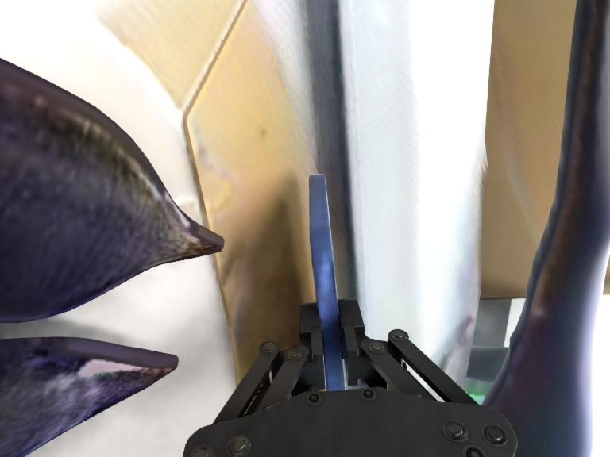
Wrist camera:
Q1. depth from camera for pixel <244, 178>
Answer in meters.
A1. ~0.195 meters

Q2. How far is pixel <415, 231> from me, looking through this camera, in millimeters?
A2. ~280 millimeters

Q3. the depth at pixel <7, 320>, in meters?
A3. ~0.094 meters

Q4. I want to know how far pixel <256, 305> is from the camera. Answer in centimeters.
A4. ~21.6 centimeters

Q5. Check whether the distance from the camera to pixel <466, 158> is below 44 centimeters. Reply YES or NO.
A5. YES

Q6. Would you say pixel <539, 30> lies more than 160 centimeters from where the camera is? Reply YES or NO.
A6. NO

